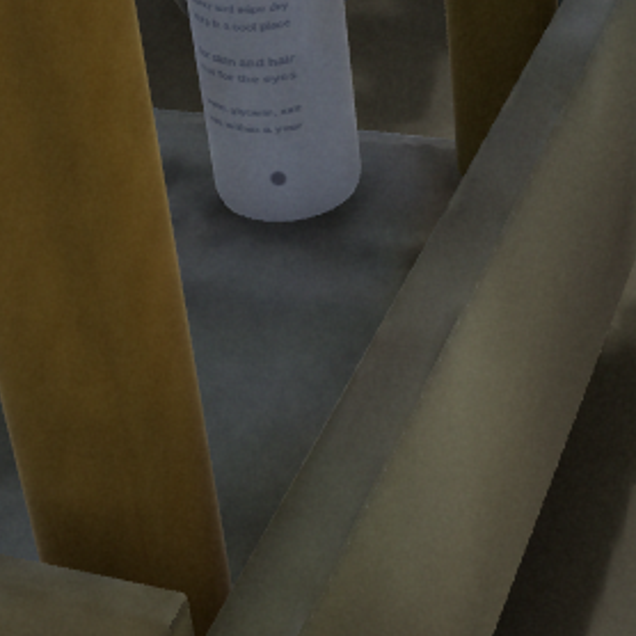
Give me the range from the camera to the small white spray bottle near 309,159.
About 40.6 cm.
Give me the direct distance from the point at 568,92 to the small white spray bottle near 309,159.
They're about 9.3 cm apart.
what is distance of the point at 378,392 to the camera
Its depth is about 25.8 cm.
